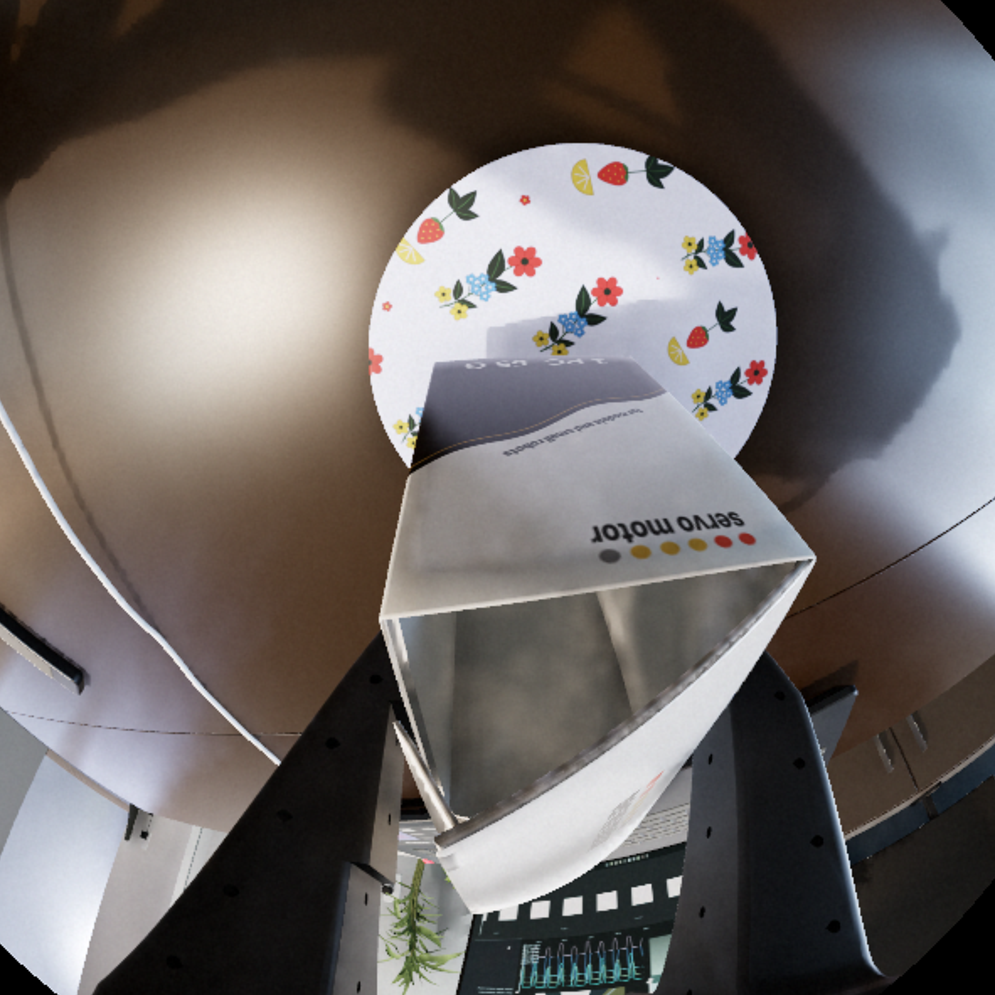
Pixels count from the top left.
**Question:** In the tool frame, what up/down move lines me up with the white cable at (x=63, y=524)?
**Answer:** down: 2.9 centimetres

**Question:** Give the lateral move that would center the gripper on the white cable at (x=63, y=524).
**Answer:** left: 16.4 centimetres

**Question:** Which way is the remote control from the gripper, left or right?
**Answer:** left

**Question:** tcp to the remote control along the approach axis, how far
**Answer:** around 5.2 centimetres

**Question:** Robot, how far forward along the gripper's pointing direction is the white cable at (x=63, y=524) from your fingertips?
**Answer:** around 4.9 centimetres

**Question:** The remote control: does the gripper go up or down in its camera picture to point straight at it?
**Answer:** down

